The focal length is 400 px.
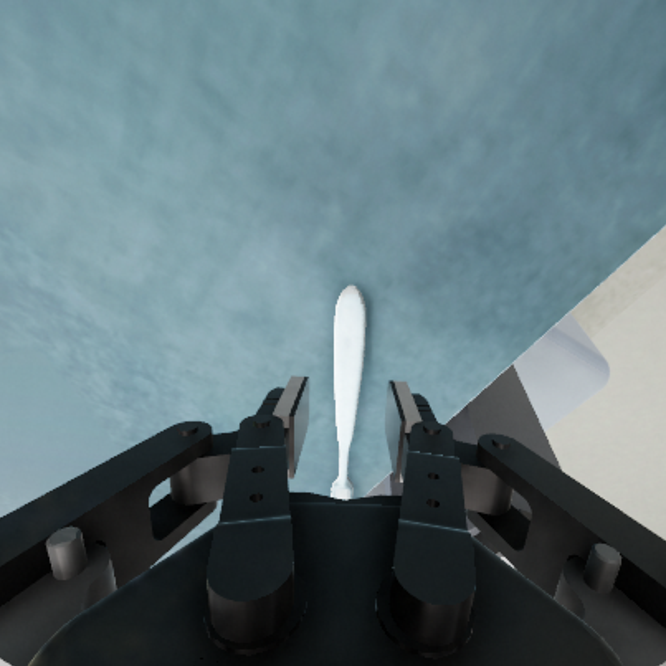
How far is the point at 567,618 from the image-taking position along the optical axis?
0.05 m

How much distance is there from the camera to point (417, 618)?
0.05 meters

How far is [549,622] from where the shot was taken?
0.175 feet

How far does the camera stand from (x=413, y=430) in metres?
0.11

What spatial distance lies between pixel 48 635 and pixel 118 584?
0.084 ft

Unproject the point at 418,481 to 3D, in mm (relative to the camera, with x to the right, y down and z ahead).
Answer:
(18, 32, 78)

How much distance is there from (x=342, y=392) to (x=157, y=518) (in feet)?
0.43

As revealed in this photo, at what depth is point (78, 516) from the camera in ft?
0.25

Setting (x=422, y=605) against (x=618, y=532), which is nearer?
(x=422, y=605)

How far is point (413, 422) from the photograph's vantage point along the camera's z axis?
117 millimetres

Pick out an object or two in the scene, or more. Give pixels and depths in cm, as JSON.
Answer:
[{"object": "toothbrush", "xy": [346, 380], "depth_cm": 21.6}]

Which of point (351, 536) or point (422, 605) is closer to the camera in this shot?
point (422, 605)

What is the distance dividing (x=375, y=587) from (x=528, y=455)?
59 mm

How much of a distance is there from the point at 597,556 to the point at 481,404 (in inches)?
15.18

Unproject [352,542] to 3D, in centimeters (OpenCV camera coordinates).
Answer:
(0.4, 4.0, 6.9)

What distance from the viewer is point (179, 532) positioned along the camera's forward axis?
99 mm

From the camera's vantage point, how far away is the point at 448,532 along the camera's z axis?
0.199 ft
